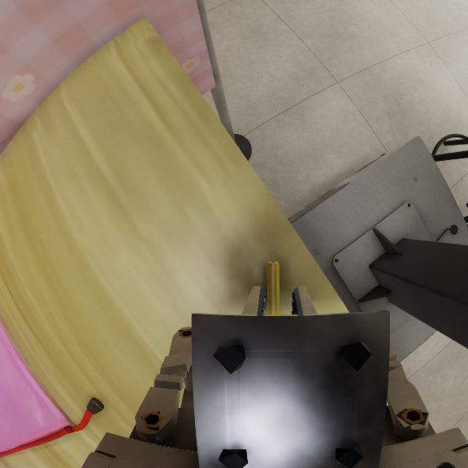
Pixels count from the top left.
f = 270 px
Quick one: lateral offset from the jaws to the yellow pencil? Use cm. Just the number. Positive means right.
-0.3
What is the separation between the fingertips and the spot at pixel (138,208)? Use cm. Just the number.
11.0
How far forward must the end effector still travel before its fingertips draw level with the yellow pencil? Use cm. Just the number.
1.6
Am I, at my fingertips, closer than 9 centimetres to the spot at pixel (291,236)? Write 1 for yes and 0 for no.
1
